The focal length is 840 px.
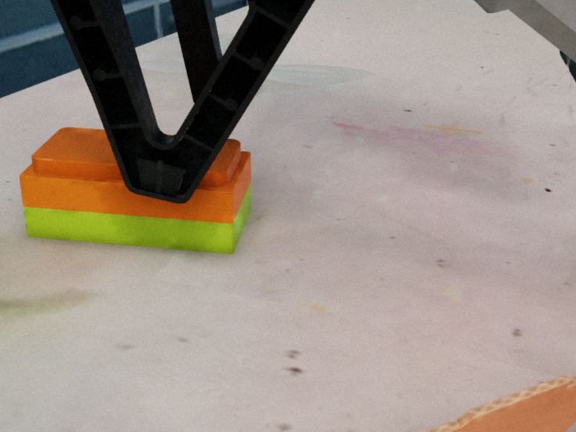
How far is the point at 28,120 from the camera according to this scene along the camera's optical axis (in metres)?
0.339

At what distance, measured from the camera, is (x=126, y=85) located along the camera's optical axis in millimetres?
193

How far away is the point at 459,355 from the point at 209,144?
79 mm

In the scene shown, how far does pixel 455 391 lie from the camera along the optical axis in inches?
7.51

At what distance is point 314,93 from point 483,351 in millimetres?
197

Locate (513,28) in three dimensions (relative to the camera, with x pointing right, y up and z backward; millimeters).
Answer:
(134, 111, -492)

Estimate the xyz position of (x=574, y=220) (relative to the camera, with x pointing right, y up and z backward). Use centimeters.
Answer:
(9.3, -0.2, -26.9)

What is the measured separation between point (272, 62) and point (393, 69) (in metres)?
0.242

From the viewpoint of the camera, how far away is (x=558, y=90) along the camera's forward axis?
0.389m

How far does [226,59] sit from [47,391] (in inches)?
3.30

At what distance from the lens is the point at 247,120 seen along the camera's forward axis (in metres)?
0.345

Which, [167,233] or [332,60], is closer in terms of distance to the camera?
[167,233]

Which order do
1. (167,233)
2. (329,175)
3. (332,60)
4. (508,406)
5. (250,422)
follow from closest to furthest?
(508,406), (250,422), (167,233), (329,175), (332,60)

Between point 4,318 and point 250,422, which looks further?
point 4,318

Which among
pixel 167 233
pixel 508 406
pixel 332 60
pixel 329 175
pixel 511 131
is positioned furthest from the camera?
pixel 332 60

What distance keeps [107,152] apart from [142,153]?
1.68 inches

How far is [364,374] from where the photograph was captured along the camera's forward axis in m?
0.196

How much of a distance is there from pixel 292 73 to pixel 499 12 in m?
0.190

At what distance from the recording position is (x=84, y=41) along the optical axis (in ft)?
0.629

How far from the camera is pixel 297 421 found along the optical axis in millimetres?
181

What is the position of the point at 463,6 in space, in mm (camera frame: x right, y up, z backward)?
(113, 135, -539)

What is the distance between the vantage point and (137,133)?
20.6cm
